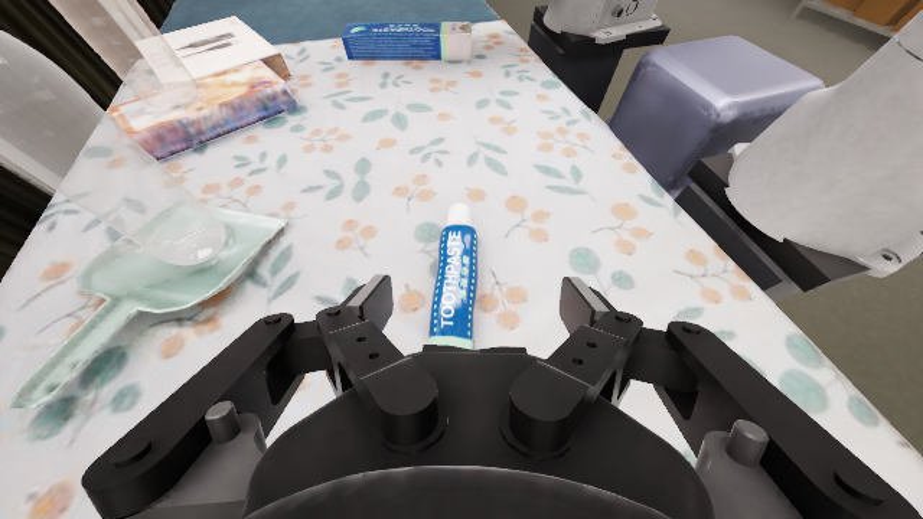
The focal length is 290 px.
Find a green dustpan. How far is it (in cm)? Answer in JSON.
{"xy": [120, 276], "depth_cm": 26.8}
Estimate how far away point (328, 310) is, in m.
0.102
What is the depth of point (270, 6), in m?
0.659
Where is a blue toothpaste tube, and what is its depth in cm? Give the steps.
Position in the image: (450, 313)
Edges: (434, 282), (477, 286)
Apparent span = √((477 − 434)² + (286 − 282)²) = 43 px
Real span ≈ 3.8 cm
Depth = focal length × real span / apparent span = 290 × 3.8 / 43 = 25.6 cm
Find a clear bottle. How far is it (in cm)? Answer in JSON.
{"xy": [98, 160], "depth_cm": 19.2}
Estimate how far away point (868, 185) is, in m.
0.232
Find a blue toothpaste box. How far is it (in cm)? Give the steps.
Position in the image: (431, 45)
Edges: (342, 41), (472, 41)
Apparent span = 472 − 342 = 130 px
Real span ≈ 22.3 cm
Depth = focal length × real span / apparent span = 290 × 22.3 / 130 = 49.7 cm
